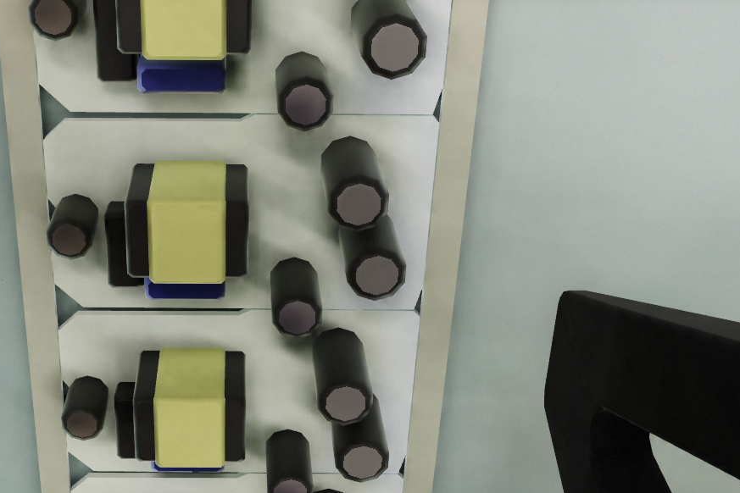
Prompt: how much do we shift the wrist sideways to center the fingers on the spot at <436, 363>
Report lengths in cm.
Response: 3.4 centimetres to the right

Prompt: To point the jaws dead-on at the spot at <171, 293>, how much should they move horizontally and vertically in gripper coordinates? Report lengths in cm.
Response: 0.6 centimetres to the left and 1.1 centimetres down

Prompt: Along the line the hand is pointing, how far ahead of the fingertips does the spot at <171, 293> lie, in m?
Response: ~0.034 metres

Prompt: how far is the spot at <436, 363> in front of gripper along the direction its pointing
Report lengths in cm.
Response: ~4.0 centimetres

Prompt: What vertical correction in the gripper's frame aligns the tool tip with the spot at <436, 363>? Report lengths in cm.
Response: 2.6 centimetres down

